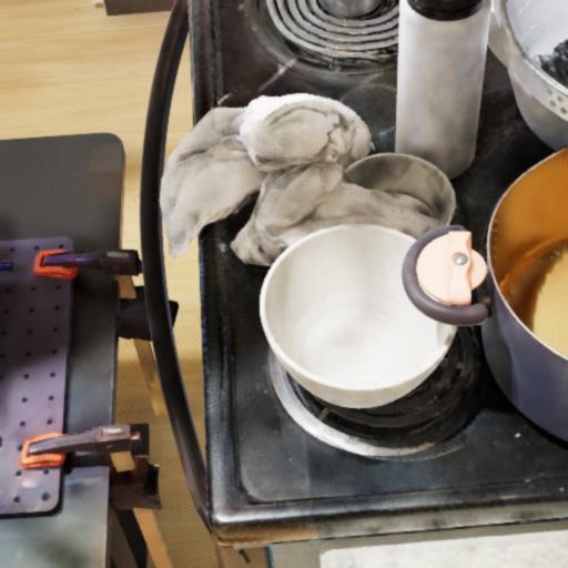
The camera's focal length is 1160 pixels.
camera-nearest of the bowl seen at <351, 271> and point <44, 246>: the bowl seen at <351, 271>
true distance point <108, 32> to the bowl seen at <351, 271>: 67.5 inches
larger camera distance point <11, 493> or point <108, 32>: point <108, 32>
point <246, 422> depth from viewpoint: 37.9 inches
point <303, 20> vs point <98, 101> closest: point <303, 20>
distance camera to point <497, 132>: 44.6 inches
